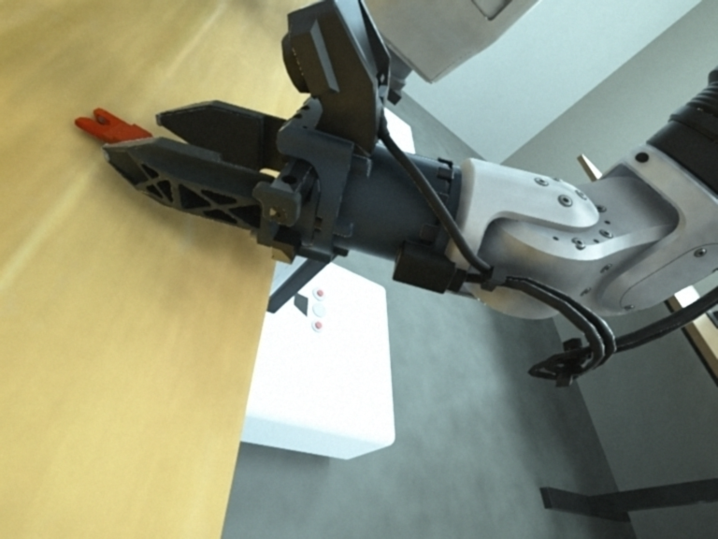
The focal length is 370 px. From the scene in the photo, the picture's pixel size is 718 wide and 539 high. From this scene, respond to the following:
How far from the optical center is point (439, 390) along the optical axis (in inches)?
55.22

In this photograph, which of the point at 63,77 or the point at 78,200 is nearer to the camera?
the point at 78,200

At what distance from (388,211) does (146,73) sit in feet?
0.57

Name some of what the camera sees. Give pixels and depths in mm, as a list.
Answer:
- clip (114, 134): 173 mm

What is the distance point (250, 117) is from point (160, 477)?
0.15 metres

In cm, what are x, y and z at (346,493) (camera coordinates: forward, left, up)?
(96.4, 3.2, -57.6)

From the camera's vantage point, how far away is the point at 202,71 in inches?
9.83

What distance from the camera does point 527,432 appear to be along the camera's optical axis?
5.316ft

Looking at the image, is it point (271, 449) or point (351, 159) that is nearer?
point (351, 159)

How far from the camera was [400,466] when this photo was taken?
1113 millimetres

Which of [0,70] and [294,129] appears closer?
[294,129]

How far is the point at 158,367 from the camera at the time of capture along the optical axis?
0.14 metres

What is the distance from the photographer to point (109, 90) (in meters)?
0.19

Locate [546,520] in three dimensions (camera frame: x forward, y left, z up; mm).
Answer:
(1397, -699, -936)

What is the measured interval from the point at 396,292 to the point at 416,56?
1225 mm

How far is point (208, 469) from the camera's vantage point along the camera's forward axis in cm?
13.3

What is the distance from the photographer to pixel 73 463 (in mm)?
111

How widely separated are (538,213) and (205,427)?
0.486 feet
